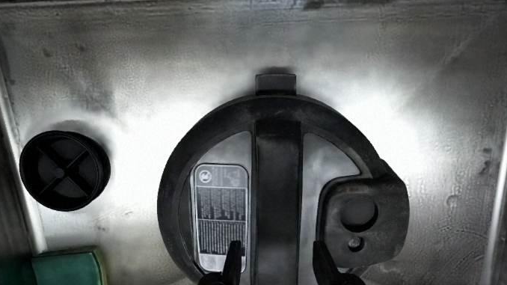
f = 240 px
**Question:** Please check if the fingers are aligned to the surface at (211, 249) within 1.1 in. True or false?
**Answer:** False

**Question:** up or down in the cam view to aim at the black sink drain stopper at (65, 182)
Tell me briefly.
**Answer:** Up, in the image.

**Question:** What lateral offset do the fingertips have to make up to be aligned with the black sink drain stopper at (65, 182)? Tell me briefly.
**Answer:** Roughly 8 in to the left for the black sink drain stopper at (65, 182).

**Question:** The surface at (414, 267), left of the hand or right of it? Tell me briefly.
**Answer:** My answer: right.

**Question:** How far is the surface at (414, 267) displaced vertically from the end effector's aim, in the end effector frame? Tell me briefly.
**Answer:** Target offset 4 in down.

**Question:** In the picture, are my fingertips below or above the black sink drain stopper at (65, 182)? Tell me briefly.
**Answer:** The fingertips appear below the black sink drain stopper at (65, 182) in the picture.

